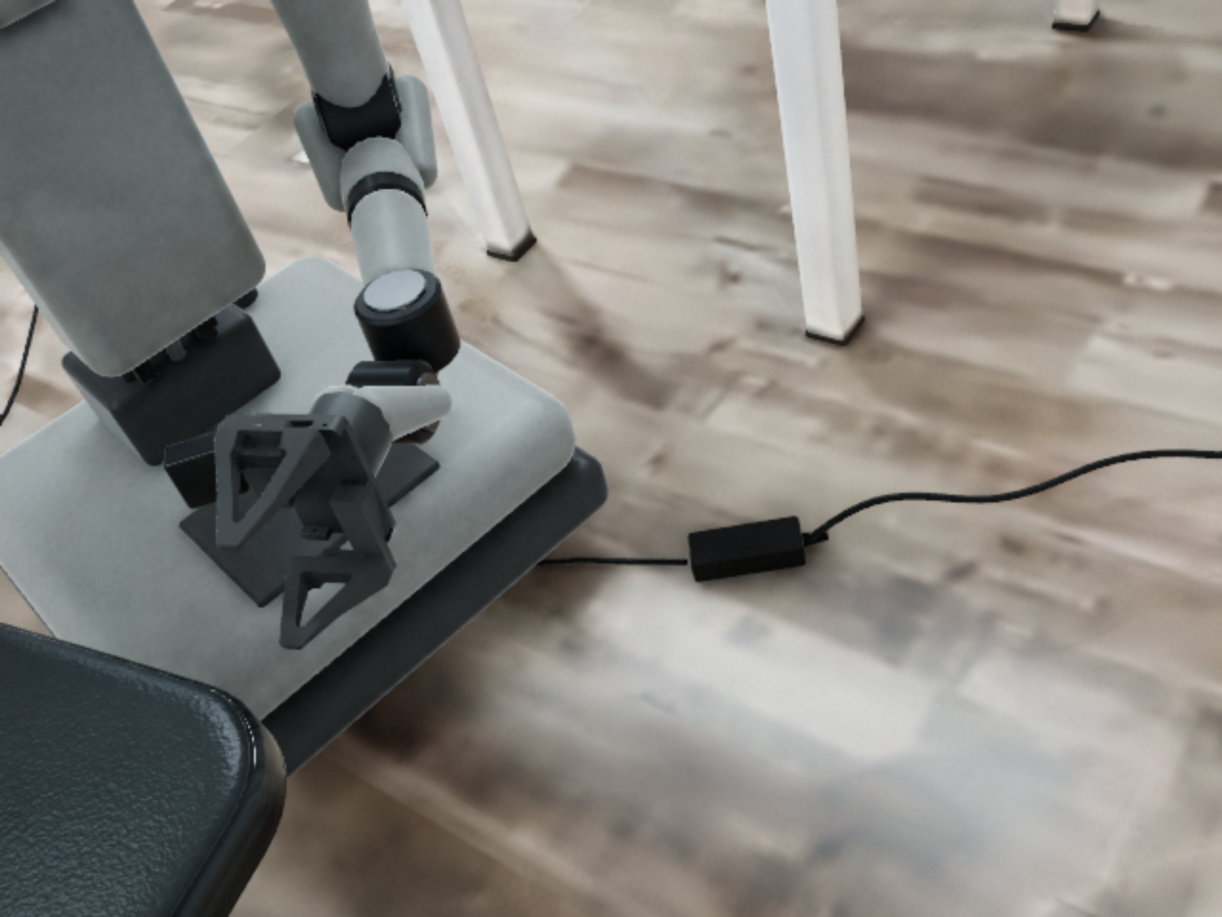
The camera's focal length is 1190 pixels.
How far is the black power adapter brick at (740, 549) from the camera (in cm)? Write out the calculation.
Actual span ≈ 13.8 cm
Edges: (689, 558), (828, 536)
Apparent span = √((828 − 689)² + (558 − 536)²) = 141 px
Distance from the camera = focal length × actual span / apparent span = 1190 × 13.8 / 141 = 116.5 cm
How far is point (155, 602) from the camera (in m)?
1.027
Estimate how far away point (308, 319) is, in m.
1.269
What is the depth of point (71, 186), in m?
0.865
